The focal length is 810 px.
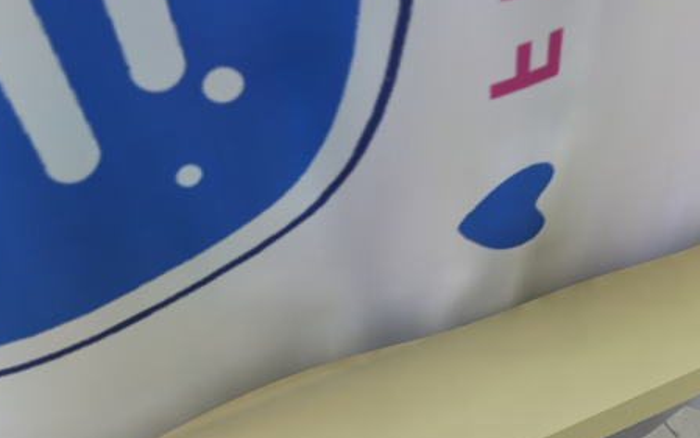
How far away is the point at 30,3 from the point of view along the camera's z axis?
0.22m

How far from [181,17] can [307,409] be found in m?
0.18

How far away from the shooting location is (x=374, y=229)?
1.033 feet

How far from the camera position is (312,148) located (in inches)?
11.13

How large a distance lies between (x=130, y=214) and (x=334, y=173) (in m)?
0.07

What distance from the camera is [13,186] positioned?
24.1 cm

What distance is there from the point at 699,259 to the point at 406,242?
0.16m

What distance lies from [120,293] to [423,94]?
127 mm

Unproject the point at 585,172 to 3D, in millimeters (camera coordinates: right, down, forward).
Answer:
(96, -19, 332)

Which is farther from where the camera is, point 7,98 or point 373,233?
point 373,233

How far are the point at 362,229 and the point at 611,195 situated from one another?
0.12 metres

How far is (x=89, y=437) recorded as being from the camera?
0.32 m

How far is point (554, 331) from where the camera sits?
0.37 m

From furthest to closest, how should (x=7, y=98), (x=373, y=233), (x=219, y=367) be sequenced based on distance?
1. (x=219, y=367)
2. (x=373, y=233)
3. (x=7, y=98)

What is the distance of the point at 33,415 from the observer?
0.30 meters

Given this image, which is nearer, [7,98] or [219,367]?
[7,98]

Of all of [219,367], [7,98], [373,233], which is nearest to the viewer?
[7,98]

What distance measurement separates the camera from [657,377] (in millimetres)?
347

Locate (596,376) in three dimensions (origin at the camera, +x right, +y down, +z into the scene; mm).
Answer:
(107, 68, 350)

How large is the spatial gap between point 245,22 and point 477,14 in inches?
2.80

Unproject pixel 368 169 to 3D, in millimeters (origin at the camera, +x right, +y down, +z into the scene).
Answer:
(7, -18, 292)

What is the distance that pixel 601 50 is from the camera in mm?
287
